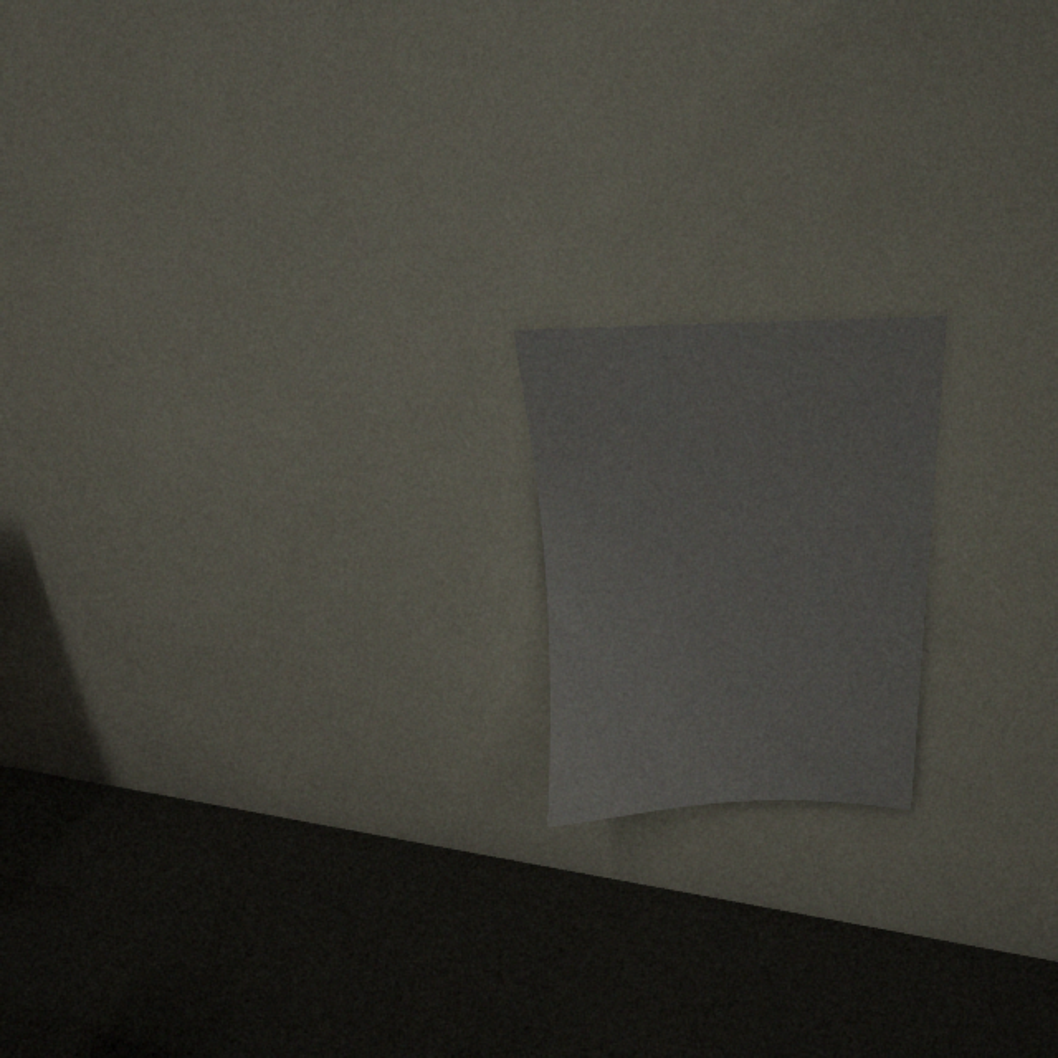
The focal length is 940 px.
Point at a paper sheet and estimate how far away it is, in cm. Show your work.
Location: (766, 493)
Edges: (545, 577), (928, 564)
Apparent size = √((928 - 545)² + (577 - 564)²) = 383 px
Physical size ≈ 20.4 cm
Depth = focal length × physical size / apparent size = 940 × 20.4 / 383 = 50.1 cm
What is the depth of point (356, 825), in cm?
74.3
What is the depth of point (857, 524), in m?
0.47
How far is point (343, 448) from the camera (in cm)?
56.3
